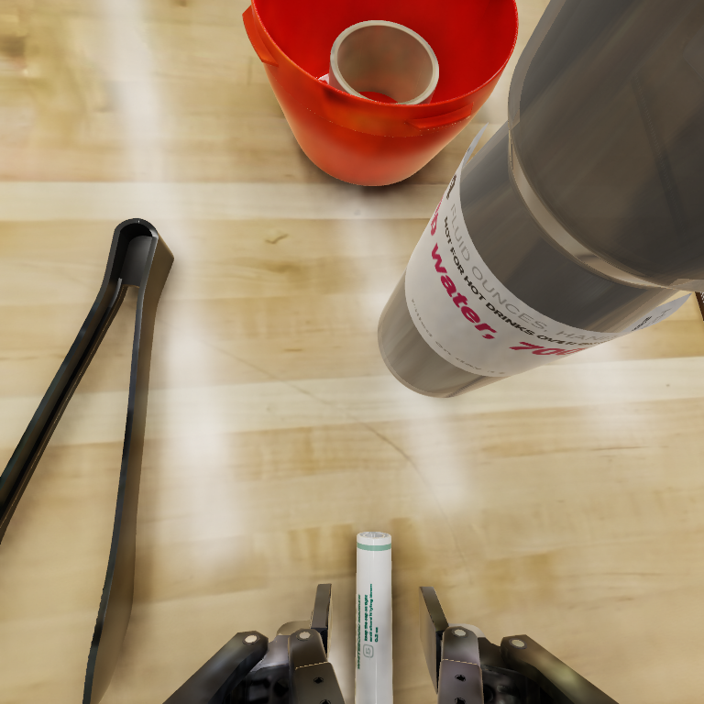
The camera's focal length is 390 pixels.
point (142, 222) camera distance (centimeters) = 20.4
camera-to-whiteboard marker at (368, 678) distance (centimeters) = 17.6
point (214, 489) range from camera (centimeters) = 20.3
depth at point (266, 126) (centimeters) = 26.1
